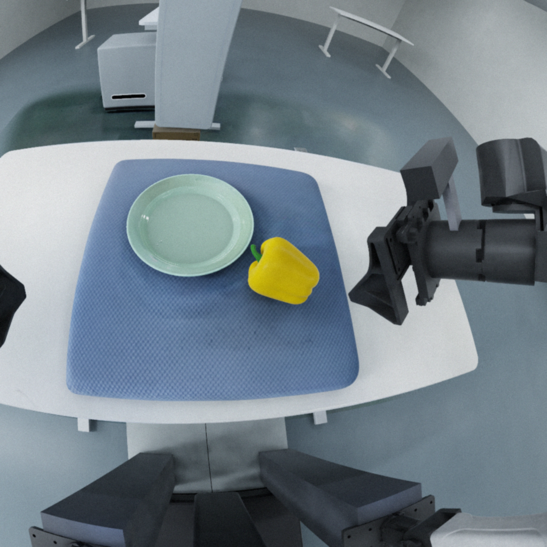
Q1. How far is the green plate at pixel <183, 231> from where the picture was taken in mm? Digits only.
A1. 423

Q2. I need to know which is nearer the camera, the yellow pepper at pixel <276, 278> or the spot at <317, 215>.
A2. yellow pepper at pixel <276, 278>

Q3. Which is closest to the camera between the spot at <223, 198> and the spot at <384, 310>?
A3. spot at <384, 310>

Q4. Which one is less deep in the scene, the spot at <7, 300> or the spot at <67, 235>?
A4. spot at <7, 300>

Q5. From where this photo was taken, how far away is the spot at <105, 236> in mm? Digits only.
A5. 388

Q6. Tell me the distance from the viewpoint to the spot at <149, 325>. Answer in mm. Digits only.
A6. 347

